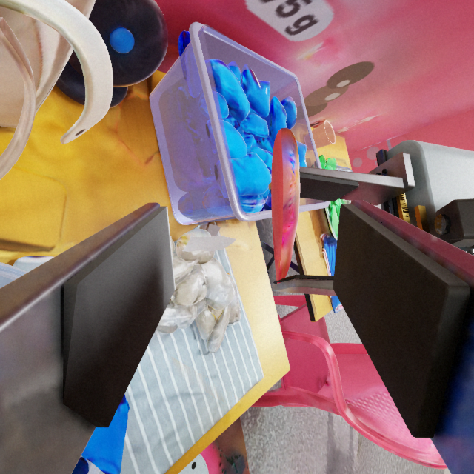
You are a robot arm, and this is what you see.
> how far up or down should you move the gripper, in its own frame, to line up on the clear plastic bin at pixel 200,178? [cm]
2.4 centimetres down
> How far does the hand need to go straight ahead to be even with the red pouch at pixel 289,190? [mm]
~51 millimetres
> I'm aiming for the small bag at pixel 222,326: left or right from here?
left
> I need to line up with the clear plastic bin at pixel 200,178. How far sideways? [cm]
7.0 centimetres to the left
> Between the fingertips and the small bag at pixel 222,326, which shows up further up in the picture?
the fingertips
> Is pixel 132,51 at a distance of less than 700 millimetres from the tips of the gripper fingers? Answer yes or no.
yes
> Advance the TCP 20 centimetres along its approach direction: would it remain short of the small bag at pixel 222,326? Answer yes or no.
yes
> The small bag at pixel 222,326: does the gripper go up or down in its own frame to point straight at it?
down
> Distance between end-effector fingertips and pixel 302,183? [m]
~0.112 metres
